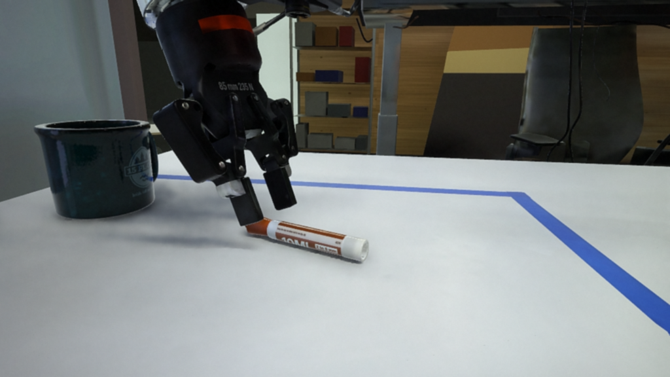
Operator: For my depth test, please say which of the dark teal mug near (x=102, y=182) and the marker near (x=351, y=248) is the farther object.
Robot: The dark teal mug
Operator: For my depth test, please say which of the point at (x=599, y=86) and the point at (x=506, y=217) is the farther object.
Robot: The point at (x=599, y=86)
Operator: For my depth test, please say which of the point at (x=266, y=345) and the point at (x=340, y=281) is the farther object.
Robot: The point at (x=340, y=281)
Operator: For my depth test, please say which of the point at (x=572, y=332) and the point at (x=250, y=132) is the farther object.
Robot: The point at (x=250, y=132)
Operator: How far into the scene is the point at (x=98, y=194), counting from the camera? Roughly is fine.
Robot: 14in
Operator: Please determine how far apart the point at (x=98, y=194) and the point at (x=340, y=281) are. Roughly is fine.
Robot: 11in
